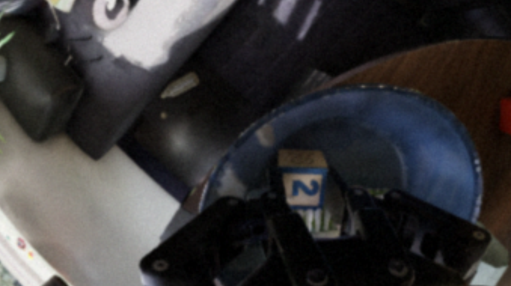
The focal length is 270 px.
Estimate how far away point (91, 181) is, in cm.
93.4
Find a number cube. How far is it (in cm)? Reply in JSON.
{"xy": [302, 191], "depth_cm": 15.9}
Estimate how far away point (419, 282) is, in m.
0.062
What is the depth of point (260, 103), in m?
1.274
